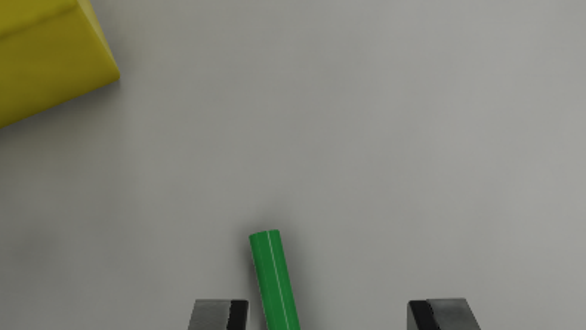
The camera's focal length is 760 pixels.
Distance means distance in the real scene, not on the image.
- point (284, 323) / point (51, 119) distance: 9.1 centimeters.
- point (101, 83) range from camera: 22.1 centimeters.
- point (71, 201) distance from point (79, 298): 2.7 centimeters.
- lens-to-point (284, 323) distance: 20.0 centimeters.
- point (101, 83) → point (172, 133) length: 2.5 centimeters.
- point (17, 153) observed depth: 22.0 centimeters.
